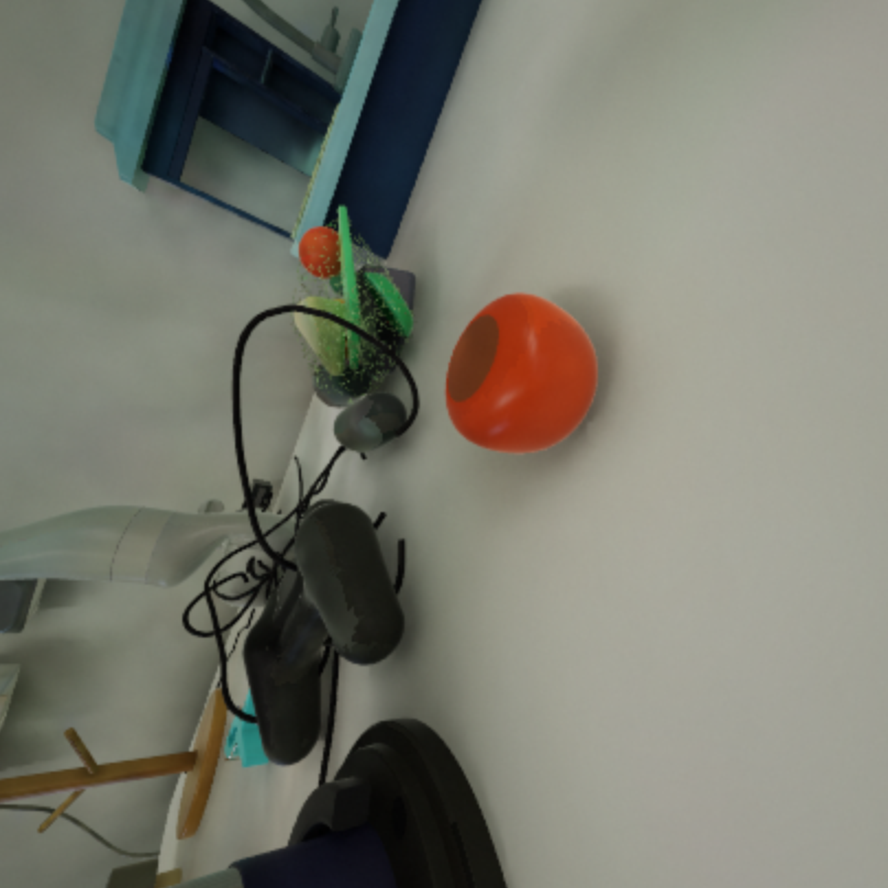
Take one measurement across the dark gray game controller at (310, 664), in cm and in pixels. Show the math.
True size ≈ 15.5 cm
Endpoints: (267, 758), (375, 527)
Size in pixels = sqrt((375 - 267)^2 + (758 - 527)^2) = 255 px
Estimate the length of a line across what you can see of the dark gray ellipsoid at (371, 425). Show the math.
True size ≈ 3.5 cm
Endpoints: (359, 400), (382, 445)
Size in pixels = sqrt((382 - 359)^2 + (445 - 400)^2) = 51 px
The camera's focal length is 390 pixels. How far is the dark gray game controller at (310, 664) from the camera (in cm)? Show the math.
Distance from the camera = focal length * true size / size in pixels = 390 * 15.5 / 255 = 23.7 cm
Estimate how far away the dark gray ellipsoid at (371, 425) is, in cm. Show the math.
Distance from the camera = focal length * true size / size in pixels = 390 * 3.5 / 51 = 26.8 cm
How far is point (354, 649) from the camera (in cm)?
18.5
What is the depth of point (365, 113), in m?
0.437
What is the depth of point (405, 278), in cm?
35.3
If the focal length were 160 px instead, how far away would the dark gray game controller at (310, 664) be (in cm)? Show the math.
Distance from the camera = focal length * true size / size in pixels = 160 * 15.5 / 255 = 9.7 cm
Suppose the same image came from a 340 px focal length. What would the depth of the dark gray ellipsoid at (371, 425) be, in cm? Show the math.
Distance from the camera = focal length * true size / size in pixels = 340 * 3.5 / 51 = 23.3 cm
